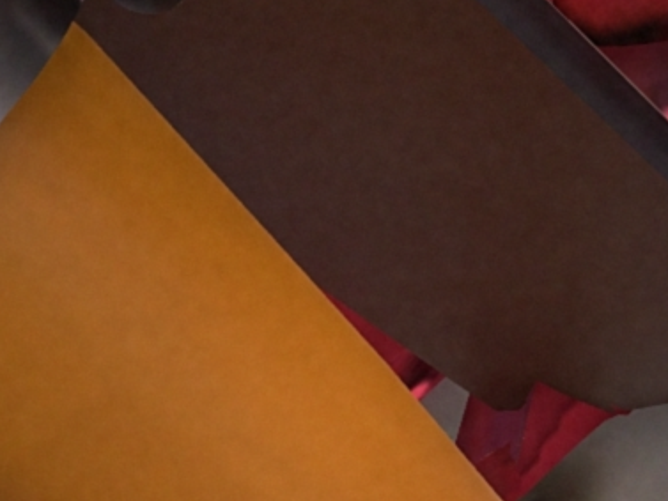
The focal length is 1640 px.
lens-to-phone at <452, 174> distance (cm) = 25.9
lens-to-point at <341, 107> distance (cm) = 24.8
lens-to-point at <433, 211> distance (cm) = 26.9
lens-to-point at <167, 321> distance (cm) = 19.8
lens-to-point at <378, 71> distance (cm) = 23.8
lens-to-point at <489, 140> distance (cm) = 24.8
